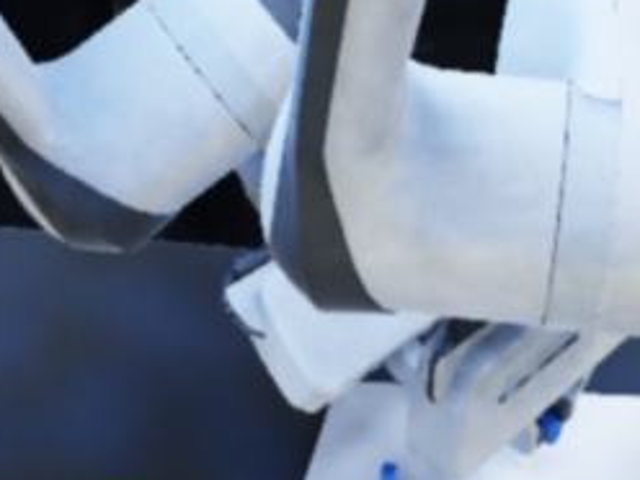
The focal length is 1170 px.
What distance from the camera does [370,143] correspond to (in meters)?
0.390

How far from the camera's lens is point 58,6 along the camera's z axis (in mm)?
1386

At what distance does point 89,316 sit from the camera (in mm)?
961

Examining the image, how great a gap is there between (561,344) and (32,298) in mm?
546

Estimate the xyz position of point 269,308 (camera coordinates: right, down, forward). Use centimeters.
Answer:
(-2.6, 3.6, 61.7)

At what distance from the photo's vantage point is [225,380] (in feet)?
2.859

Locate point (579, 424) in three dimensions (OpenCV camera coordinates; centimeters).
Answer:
(17.6, 12.5, 77.8)

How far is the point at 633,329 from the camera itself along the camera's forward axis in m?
0.427

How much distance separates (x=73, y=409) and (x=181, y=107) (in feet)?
1.194

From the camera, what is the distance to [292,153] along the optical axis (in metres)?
0.400

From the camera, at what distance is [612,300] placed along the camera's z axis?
41.3 centimetres

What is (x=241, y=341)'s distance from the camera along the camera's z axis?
0.909 meters

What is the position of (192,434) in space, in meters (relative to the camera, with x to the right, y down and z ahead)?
(-0.088, 0.135, 0.825)

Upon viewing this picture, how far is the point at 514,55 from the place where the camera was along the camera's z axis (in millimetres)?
486

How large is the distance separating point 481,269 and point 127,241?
9.53 inches

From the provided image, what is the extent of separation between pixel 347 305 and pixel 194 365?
46.5 cm
